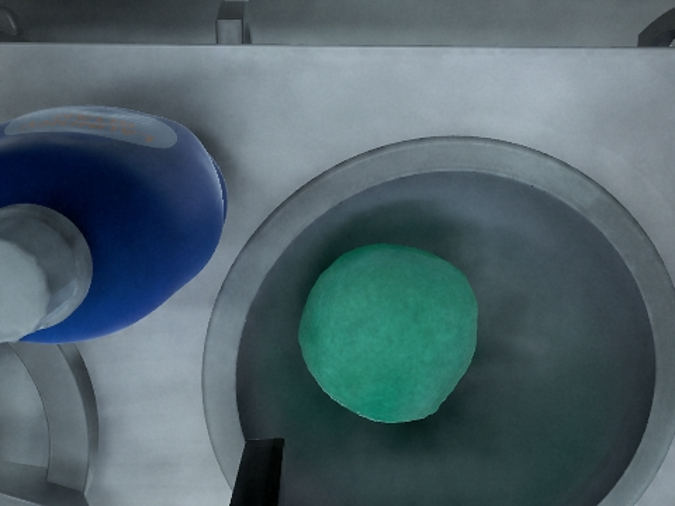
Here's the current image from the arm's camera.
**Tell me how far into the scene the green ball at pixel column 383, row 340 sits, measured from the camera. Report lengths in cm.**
29.2 centimetres.

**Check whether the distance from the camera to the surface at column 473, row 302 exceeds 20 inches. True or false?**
False.

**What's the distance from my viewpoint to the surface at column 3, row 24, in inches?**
11.7 inches.

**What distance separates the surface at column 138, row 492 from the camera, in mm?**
295 millimetres.

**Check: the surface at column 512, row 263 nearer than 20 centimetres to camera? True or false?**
False.

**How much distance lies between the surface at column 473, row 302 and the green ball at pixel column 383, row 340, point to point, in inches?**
1.5 inches.

